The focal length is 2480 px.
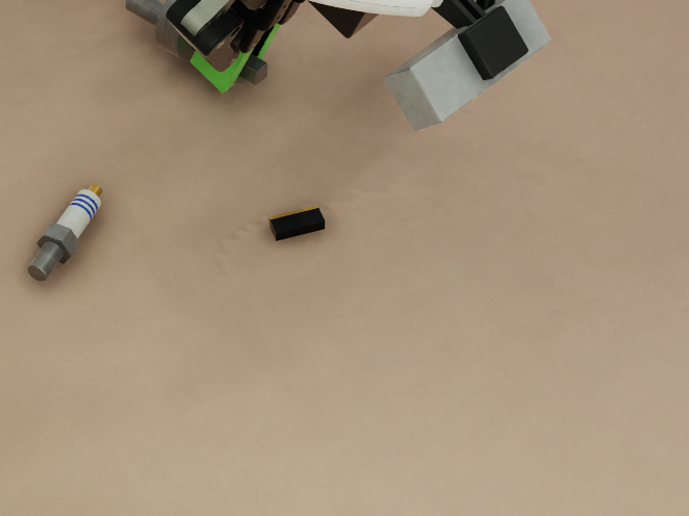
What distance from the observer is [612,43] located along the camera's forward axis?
1.237 metres

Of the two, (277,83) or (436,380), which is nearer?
(436,380)

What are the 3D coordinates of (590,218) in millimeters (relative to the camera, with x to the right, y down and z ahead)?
(115, -18, 1159)

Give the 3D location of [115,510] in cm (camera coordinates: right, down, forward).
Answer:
(-9.7, 10.7, 104.6)

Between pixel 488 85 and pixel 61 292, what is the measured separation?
0.219m

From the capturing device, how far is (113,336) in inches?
43.66

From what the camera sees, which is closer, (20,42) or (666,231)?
(666,231)

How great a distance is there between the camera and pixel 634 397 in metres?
1.090

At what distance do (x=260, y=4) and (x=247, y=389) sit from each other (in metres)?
0.175

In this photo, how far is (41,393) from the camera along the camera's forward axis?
1.087 meters

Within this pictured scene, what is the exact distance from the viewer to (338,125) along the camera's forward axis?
1197 millimetres

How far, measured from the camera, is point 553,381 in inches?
43.13

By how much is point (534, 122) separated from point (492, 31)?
0.146 metres

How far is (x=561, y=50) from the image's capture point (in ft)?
4.046

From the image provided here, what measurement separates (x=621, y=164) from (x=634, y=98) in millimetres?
46

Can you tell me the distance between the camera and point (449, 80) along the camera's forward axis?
1053 mm
